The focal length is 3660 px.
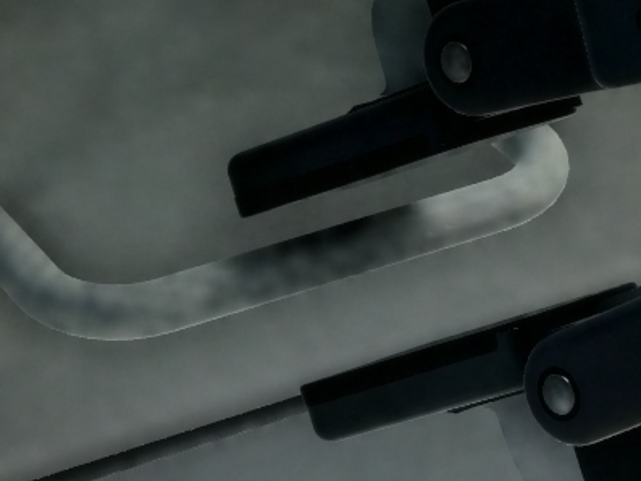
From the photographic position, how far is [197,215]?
0.438 m

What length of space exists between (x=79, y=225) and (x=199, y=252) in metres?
0.017

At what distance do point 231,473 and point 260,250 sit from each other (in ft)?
0.179

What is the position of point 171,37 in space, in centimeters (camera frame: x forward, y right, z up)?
(42.4, -1.7, 2.3)

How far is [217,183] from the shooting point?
437 millimetres

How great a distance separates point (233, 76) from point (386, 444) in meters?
0.061

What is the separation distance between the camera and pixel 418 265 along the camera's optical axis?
45.8cm

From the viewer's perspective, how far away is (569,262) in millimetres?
470

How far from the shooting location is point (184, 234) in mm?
438

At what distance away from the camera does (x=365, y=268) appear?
0.414m

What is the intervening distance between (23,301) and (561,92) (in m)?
0.074

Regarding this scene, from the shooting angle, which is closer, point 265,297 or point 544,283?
point 265,297

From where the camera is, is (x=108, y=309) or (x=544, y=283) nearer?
(x=108, y=309)

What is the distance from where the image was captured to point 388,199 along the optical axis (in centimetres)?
45.1

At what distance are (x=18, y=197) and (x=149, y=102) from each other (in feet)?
0.062

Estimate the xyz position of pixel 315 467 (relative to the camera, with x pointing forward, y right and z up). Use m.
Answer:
(0.463, -0.001, -0.029)

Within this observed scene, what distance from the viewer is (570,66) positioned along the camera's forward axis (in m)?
0.364

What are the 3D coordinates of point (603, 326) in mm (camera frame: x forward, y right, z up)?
(368, 28, -9)

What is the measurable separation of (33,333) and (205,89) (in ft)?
0.116

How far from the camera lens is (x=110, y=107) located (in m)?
0.425
